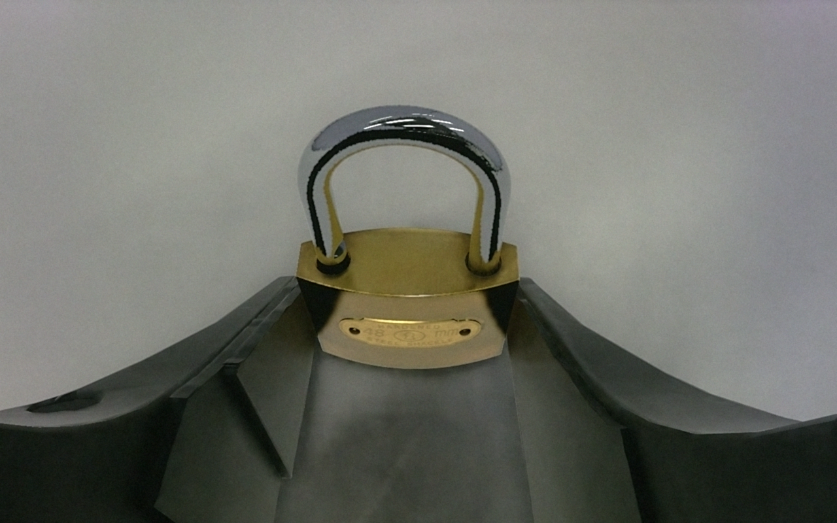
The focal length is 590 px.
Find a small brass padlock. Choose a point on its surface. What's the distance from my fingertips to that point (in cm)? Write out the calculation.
Where the fingertips would meet: pixel (409, 269), depth ≈ 14.5 cm
Small brass padlock: pixel (416, 281), depth ≈ 12.5 cm
Forward = object depth - fingertip depth = 12.5 - 14.5 = -2.0 cm
Right of the fingertips ≈ 0.2 cm
Down from the fingertips ≈ 0.2 cm
Straight-line distance = sqrt(forward^2 + right^2 + down^2) = sqrt((-2.0)^2 + 0.2^2 + 0.2^2) = 2.0 cm
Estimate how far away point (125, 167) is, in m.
0.179
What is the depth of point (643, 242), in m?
0.196
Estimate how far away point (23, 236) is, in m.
0.167
